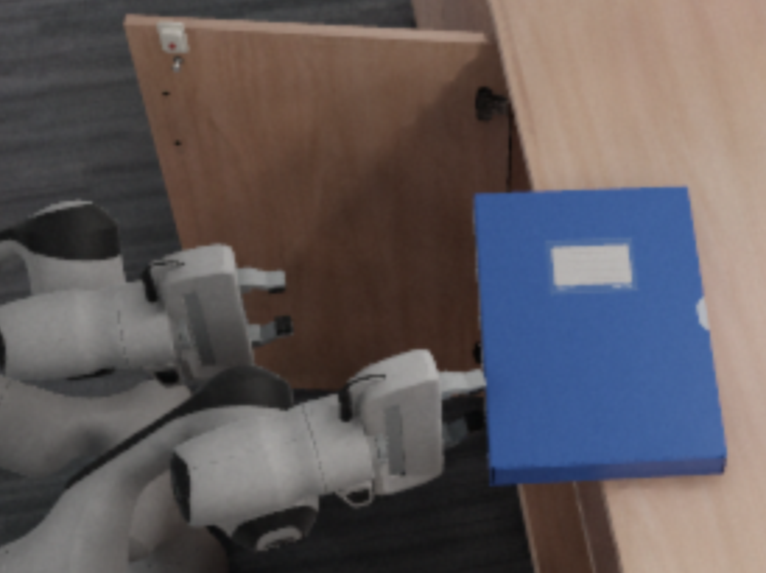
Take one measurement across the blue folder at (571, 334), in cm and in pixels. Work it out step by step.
Real size ≈ 22.5 cm
Edge pixels: (480, 340), (709, 327)
Size in the image = sqrt((709 - 480)^2 + (340 - 327)^2) = 229 px
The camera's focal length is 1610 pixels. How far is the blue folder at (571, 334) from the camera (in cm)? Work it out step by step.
Depth = focal length * real size / size in the image = 1610 * 22.5 / 229 = 158.2 cm
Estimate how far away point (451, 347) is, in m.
2.425
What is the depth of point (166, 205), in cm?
275.7
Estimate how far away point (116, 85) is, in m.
2.894
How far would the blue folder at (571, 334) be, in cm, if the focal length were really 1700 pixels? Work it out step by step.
Depth = focal length * real size / size in the image = 1700 * 22.5 / 229 = 167.0 cm
